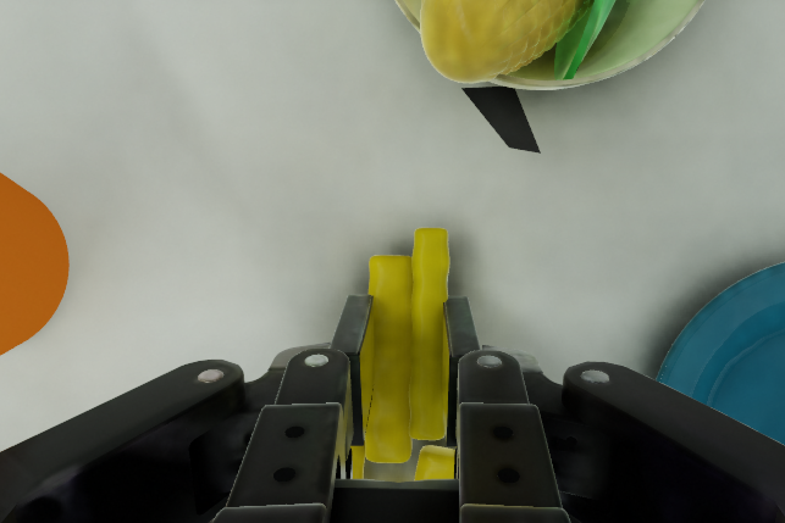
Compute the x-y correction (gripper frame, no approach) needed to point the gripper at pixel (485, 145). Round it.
That's 2cm to the right and 5cm up.

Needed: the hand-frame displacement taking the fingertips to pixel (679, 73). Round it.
Travel 8cm to the right, 7cm up and 3cm forward.

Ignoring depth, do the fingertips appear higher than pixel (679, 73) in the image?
No.

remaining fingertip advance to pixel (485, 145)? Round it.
Pixel (485, 145) is 3cm ahead.

